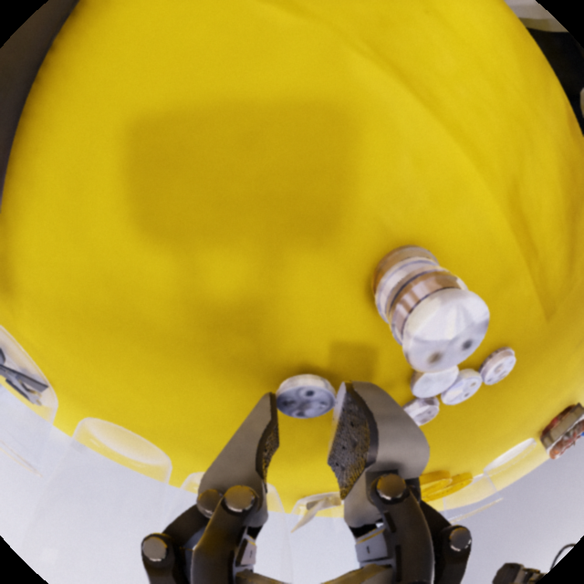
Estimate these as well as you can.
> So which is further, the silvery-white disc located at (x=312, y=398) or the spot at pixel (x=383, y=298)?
the silvery-white disc located at (x=312, y=398)
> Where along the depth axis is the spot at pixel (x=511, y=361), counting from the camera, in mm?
106 millimetres
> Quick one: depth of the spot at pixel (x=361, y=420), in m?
0.068 metres
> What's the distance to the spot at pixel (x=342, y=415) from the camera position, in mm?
81 millimetres
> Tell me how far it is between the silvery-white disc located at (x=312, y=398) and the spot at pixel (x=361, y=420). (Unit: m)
0.034 metres
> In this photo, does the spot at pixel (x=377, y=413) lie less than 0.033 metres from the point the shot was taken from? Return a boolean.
false
